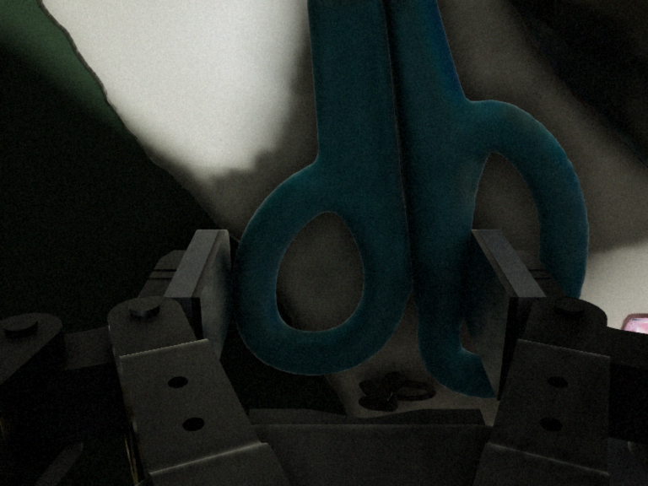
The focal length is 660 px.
Give the two-axis move, ignoring depth, that centers the gripper on point column 138, row 191. In inches, please. Answer: Approximately 2 inches left and 0 inches up.
Does the hand's line of travel pass the small dark looped scrap near column 393, row 378 at a distance of 1.2 inches or less? True or false? Answer: false
Identify whether point column 582, row 31 is left or right of the gripper in the image. Answer: Right, as far as I can tell.
how far in front of the tool tip is point column 138, row 191, along the approach
In inches, please. Answer: 1 inch along the approach axis.
Q: in the gripper's own frame, how should the end effector translate to align with point column 32, row 305, in inches? Answer: I'd say 3 inches left and 1 inch down.
After going 1.3 inches forward, am I still short of point column 582, row 31? True or false? Answer: false
How deep is point column 32, row 305 relative to the fingertips, in the gripper's pointing direction, in inches? Answer: Still 1 inch.
